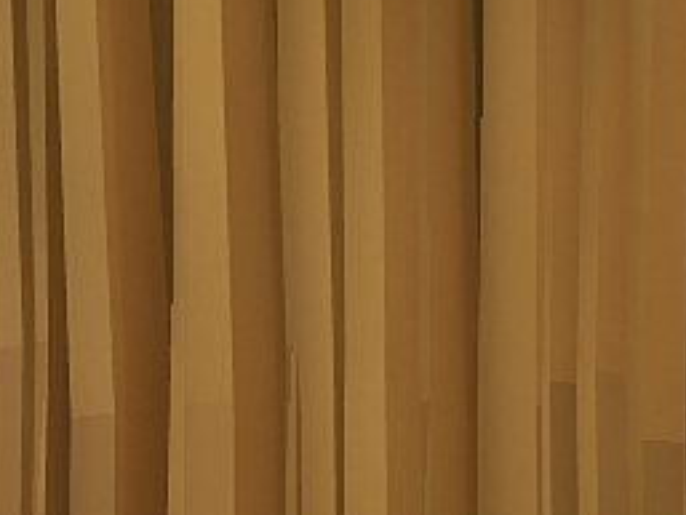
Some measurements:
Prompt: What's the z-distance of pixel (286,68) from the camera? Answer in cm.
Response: 5.7 cm.

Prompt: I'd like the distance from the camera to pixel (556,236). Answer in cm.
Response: 5.4 cm.

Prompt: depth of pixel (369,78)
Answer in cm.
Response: 5.5 cm.

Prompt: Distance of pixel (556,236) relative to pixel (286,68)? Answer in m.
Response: 0.011 m.

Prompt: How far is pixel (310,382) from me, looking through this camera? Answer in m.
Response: 0.055 m.

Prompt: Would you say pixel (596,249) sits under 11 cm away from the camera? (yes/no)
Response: Yes.

